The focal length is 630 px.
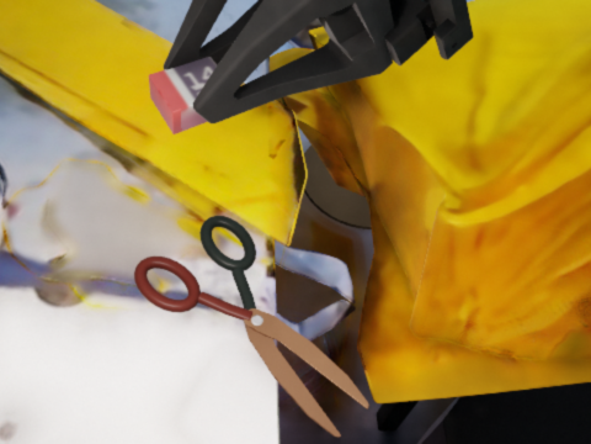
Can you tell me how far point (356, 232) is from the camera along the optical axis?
1.204m

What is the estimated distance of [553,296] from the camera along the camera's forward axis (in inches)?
16.43

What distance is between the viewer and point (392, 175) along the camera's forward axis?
51.7cm

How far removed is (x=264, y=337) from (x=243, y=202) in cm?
6.7

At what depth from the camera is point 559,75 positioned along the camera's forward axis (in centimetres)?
39.4

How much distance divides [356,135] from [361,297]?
571mm

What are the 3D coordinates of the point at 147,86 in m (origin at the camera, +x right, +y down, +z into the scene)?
(-0.075, -0.068, 0.322)

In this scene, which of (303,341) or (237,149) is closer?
(303,341)

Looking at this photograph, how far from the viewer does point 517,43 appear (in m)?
0.464

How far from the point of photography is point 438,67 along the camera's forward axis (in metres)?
0.494

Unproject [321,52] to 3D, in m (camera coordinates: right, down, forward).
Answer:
(0.011, -0.069, 0.259)

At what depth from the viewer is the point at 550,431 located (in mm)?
745

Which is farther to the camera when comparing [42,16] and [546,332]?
[546,332]

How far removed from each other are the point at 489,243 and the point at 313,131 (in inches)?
9.62

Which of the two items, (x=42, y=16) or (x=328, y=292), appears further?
(x=328, y=292)

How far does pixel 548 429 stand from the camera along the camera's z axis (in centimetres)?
74.5

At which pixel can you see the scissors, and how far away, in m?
(288, 379), 0.245 m

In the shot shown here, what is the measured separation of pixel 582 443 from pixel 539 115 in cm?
52.6
